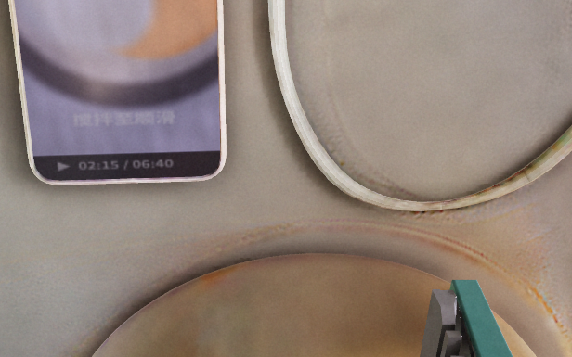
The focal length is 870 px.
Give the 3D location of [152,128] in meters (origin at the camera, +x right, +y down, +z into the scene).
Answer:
(-0.051, -0.019, 0.331)

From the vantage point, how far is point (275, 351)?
296 mm

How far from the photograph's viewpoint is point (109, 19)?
31.3 cm

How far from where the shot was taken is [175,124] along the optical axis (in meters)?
0.331

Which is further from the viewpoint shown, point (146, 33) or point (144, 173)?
point (144, 173)

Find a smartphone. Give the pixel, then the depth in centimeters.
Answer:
[92, 12], 31.1 centimeters

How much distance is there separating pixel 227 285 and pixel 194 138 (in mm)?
60

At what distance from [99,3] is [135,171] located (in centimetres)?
6.6

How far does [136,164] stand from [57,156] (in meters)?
0.031

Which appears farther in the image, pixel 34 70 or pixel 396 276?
pixel 396 276

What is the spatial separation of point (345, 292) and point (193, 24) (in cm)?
11.4

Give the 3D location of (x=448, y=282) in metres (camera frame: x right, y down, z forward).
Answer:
(0.068, 0.044, 0.373)

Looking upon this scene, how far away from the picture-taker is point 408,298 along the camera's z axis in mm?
336

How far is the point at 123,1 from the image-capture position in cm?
31.1

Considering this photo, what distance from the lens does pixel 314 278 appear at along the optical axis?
0.340m

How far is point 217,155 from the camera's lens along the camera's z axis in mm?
337

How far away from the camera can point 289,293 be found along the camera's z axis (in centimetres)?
33.0
